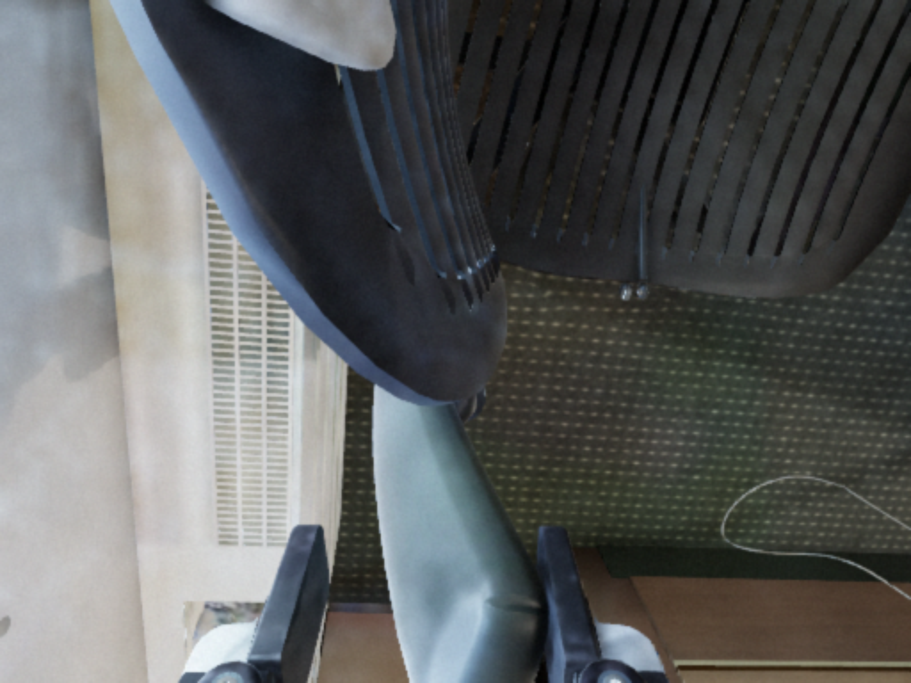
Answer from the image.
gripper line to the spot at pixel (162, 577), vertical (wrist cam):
down by 9.2 inches
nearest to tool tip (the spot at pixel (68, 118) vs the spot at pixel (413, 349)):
the spot at pixel (413, 349)
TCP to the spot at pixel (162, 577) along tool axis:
8.4 inches
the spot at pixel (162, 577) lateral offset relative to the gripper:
left by 8.4 inches
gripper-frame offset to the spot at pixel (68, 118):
left by 7.8 inches / up by 3.5 inches / forward by 8.3 inches
